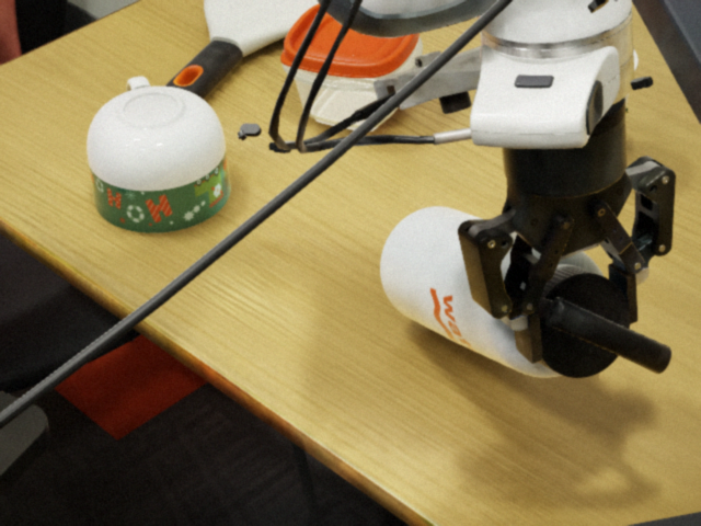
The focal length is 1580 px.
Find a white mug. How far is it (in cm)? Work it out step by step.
Location: (163, 156)
Endpoints: (88, 163), (225, 144)
Apparent size = sqrt((225 - 88)^2 + (163 - 144)^2) = 138 px
Physical size: about 11.6 cm
Depth = focal length * physical size / apparent size = 1580 * 11.6 / 138 = 132.8 cm
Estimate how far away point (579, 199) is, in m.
0.96
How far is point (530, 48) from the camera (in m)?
0.88
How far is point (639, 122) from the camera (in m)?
1.44
